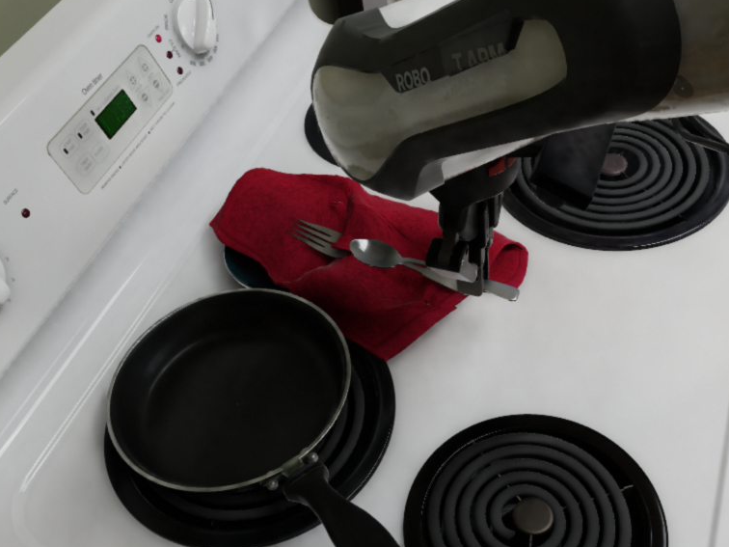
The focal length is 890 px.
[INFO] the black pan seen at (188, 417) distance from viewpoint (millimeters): 751
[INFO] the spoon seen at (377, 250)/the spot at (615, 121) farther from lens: spoon seen at (377, 250)
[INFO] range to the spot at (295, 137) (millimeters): 1011
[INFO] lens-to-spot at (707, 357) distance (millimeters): 740
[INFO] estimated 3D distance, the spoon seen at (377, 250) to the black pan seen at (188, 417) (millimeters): 216
